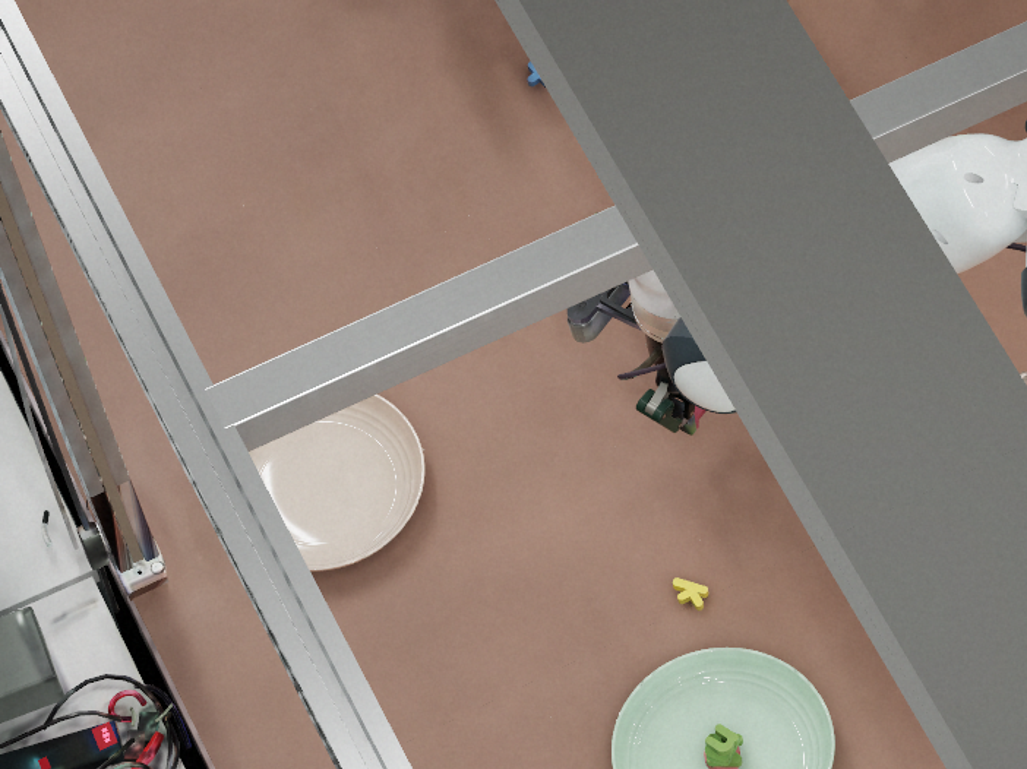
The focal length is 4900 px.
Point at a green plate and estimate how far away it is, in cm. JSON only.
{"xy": [641, 768], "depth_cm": 437.6}
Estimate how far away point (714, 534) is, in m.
4.49
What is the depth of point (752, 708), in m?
4.40
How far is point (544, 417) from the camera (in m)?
4.56
